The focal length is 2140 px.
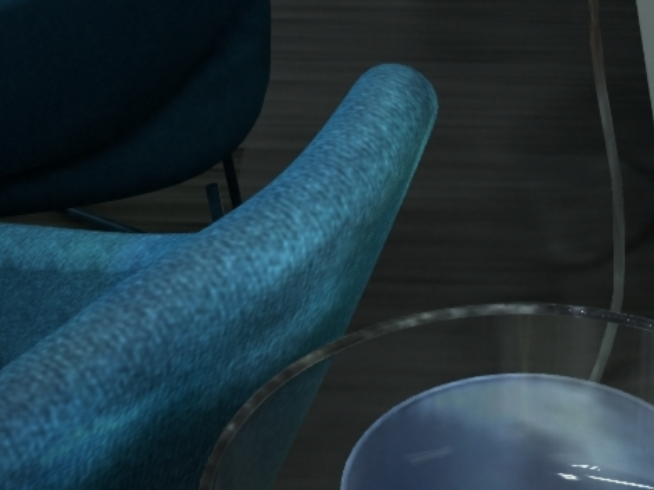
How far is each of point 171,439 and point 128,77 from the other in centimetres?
83.1

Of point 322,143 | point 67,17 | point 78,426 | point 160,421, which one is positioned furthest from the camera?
point 67,17

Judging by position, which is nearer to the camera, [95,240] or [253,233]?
[253,233]

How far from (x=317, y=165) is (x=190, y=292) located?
0.358 ft

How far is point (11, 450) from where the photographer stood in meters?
0.83

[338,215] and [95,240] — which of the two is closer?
[338,215]

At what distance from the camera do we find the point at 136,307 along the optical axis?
877 mm

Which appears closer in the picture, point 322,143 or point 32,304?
point 322,143

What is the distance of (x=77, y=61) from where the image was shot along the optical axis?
1702 mm

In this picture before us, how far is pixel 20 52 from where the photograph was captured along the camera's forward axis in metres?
1.69

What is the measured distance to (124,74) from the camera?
5.660 feet

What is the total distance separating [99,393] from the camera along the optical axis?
2.801 ft

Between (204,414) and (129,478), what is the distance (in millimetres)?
48

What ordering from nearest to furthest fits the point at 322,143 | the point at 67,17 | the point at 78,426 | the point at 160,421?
the point at 78,426
the point at 160,421
the point at 322,143
the point at 67,17

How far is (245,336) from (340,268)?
0.08m

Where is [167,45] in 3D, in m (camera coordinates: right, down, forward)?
(-0.128, -0.161, 1.725)

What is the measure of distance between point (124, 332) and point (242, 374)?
0.10 metres

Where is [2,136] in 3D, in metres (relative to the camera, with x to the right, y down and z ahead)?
(-0.264, -0.088, 1.742)

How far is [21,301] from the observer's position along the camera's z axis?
1.41m

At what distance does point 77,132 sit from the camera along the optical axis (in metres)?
1.76

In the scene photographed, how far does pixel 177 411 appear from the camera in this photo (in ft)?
3.02

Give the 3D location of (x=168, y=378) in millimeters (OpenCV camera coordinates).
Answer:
(-66, 56, 892)

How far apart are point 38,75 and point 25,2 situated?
68 millimetres
